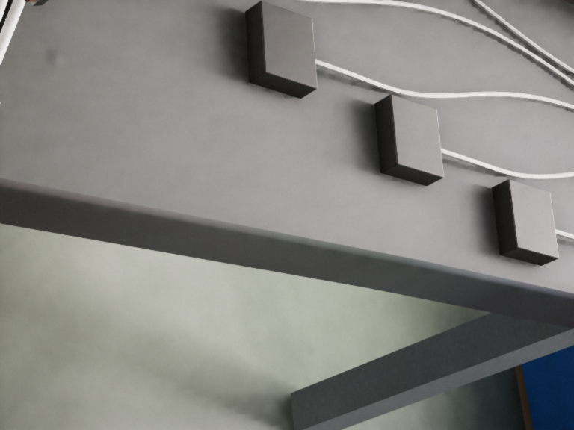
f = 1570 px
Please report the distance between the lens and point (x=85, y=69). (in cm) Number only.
51.6

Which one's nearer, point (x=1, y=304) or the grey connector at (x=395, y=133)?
grey connector at (x=395, y=133)

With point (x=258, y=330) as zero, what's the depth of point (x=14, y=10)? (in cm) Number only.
-106.6

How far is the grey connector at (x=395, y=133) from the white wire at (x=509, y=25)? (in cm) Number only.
11.1

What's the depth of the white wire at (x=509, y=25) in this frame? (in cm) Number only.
67.2

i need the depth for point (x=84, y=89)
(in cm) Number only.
51.3

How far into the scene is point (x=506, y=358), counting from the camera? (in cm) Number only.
136.1

